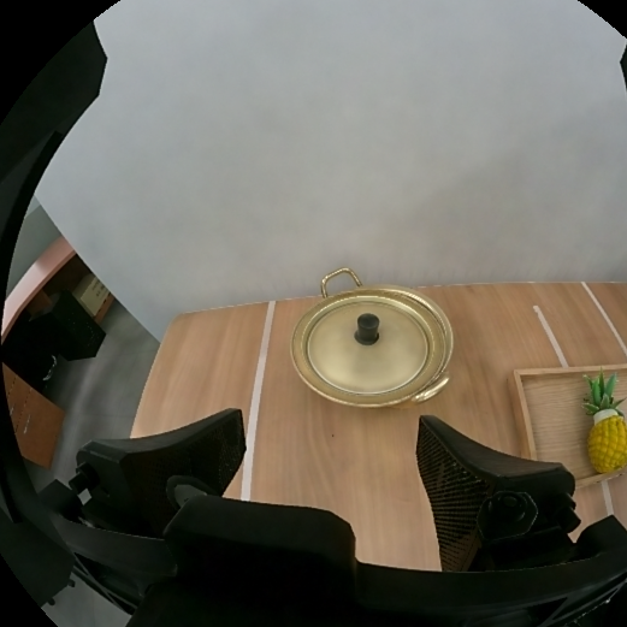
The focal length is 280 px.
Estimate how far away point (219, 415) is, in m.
0.10
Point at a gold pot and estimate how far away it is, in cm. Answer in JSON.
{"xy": [439, 318], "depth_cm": 31.9}
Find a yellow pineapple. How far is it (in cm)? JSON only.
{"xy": [607, 454], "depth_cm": 19.6}
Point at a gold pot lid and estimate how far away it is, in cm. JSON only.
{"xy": [352, 368], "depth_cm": 27.7}
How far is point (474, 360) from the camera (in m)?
0.36
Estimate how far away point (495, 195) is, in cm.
30.4
